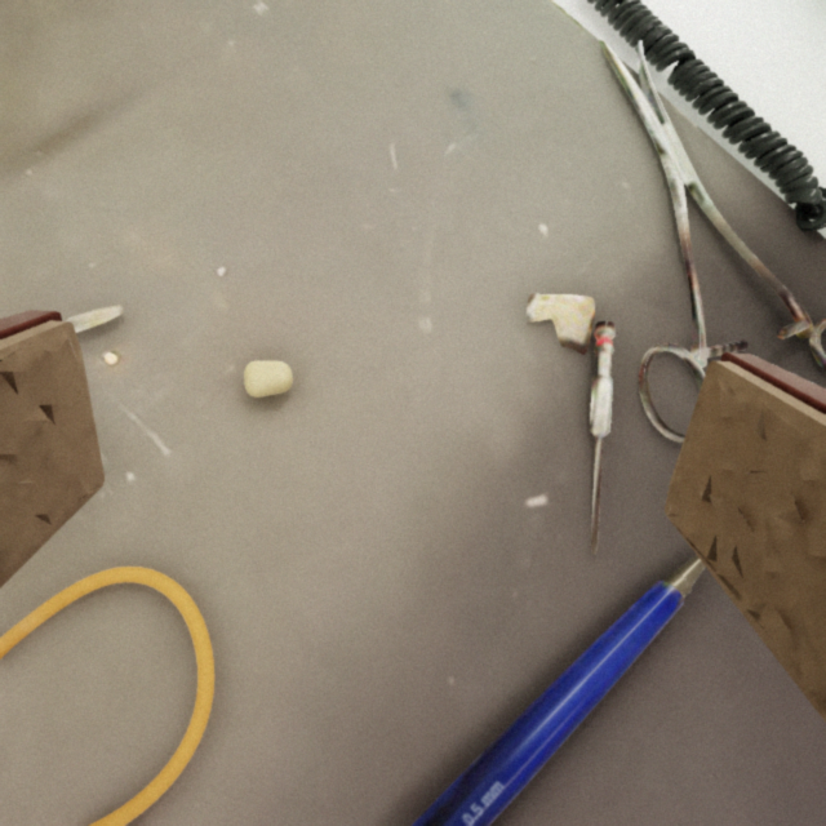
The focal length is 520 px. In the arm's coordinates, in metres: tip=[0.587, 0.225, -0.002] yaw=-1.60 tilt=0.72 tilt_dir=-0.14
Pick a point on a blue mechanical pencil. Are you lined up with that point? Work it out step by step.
Blue mechanical pencil: pixel (633, 633)
Where the gripper would land if lowered straight down: (366, 489)
Error right in the image ≈ 0.061 m
Error up in the image ≈ -0.029 m
Image right, in the arm's axes = (cos(yaw), sin(yaw)) = (cos(-1.60), sin(-1.60)) = (-0.029, -1.000)
Image up, in the arm's axes = (-sin(yaw), cos(yaw)) = (1.000, -0.029)
Move = error right · image right + error up · image up = 0.061 · (-0.029, -1.000) + (-0.029) · (1.000, -0.029) = (-0.031, -0.060) m
Target = tip + move = (0.587, 0.225) + (-0.031, -0.060) = (0.556, 0.165) m
Distance to move = √((-0.031)² + (-0.060)²) = 0.068 m
Lined up (within 0.02 m)? 0.068 ≥ 0.02, so no
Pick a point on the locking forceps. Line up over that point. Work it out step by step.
Locking forceps: pixel (657, 112)
Where the gripper would land if lowered straight down: (366, 489)
Error right in the image ≈ 0.083 m
Error up in the image ≈ 0.123 m
Image right, in the arm's axes = (cos(yaw), sin(yaw)) = (cos(-1.60), sin(-1.60)) = (-0.029, -1.000)
Image up, in the arm's axes = (-sin(yaw), cos(yaw)) = (1.000, -0.029)
Move = error right · image right + error up · image up = 0.083 · (-0.029, -1.000) + 0.123 · (1.000, -0.029) = (0.121, -0.087) m
Target = tip + move = (0.587, 0.225) + (0.121, -0.087) = (0.708, 0.138) m
Distance to move = √(0.121² + (-0.087)²) = 0.149 m
Lined up to begin with (within 0.02 m)? 0.149 ≥ 0.02, so no
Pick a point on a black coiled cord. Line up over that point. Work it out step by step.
Black coiled cord: pixel (791, 183)
Where the gripper would land if lowered straight down: (366, 489)
Error right in the image ≈ 0.128 m
Error up in the image ≈ 0.104 m
Image right, in the arm's axes = (cos(yaw), sin(yaw)) = (cos(-1.60), sin(-1.60)) = (-0.029, -1.000)
Image up, in the arm's axes = (-sin(yaw), cos(yaw)) = (1.000, -0.029)
Move = error right · image right + error up · image up = 0.128 · (-0.029, -1.000) + 0.104 · (1.000, -0.029) = (0.100, -0.131) m
Target = tip + move = (0.587, 0.225) + (0.100, -0.131) = (0.687, 0.094) m
Distance to move = √(0.100² + (-0.131)²) = 0.165 m
Lined up to begin with (within 0.02 m)? 0.165 ≥ 0.02, so no
